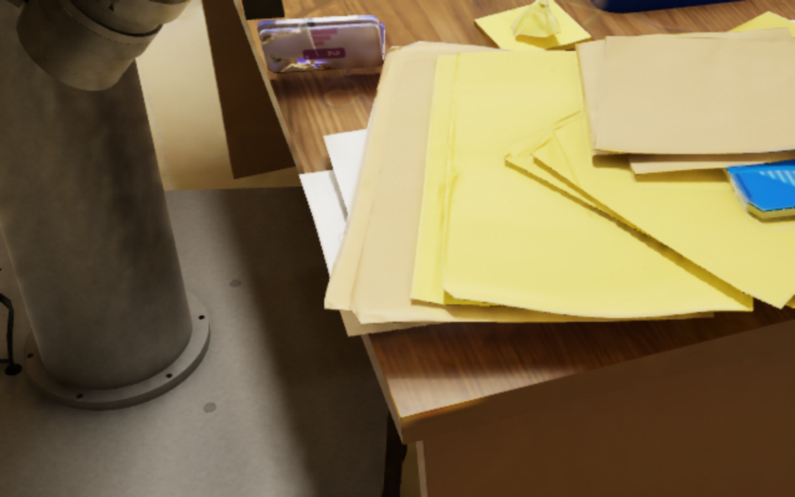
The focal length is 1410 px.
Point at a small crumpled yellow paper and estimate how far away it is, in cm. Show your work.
Pixel: (543, 26)
Endpoints: (510, 28), (553, 15)
Size in the image = √((553 − 510)² + (28 − 15)²) = 45 px
Actual size ≈ 4.0 cm
Distance = focal length × actual size ÷ size in the image = 1410 × 4.0 ÷ 45 = 125.3 cm
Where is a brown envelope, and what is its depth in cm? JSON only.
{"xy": [737, 82], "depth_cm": 104.4}
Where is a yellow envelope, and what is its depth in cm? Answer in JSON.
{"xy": [519, 149], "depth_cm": 101.4}
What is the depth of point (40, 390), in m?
1.41
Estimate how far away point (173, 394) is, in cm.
139.5
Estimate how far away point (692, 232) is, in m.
0.93
